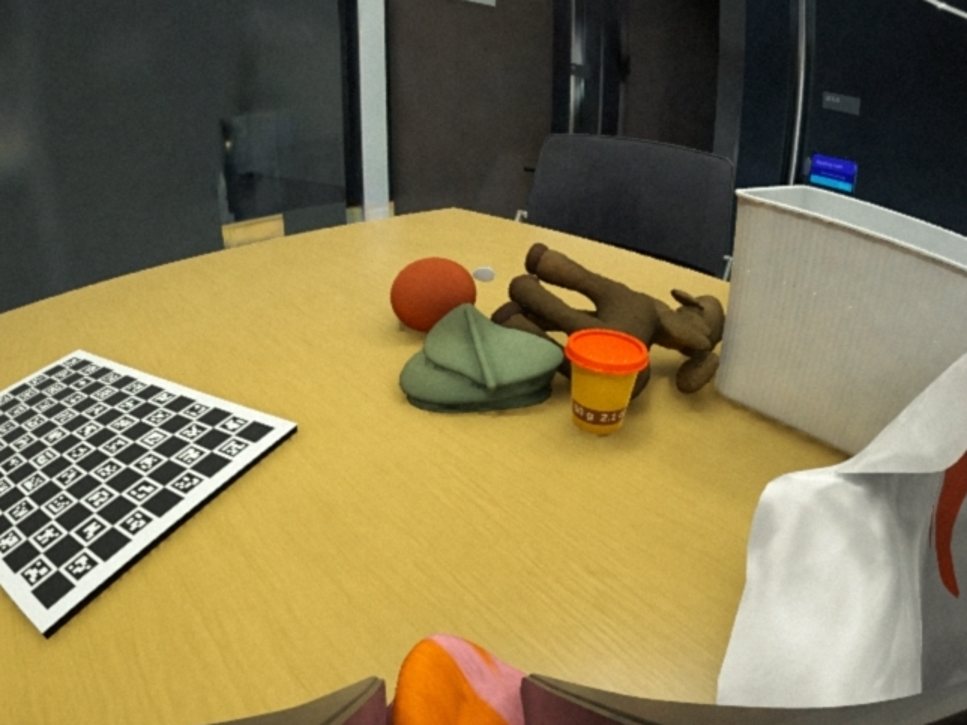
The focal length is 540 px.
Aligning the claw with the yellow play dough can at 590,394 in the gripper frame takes 10.3 centimetres right and 3.1 centimetres down.
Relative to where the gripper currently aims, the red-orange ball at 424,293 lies 0.5 centimetres left and 1.1 centimetres up.
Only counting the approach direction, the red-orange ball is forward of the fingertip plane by 41.0 centimetres.
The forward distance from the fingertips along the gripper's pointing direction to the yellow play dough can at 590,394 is 25.9 centimetres.
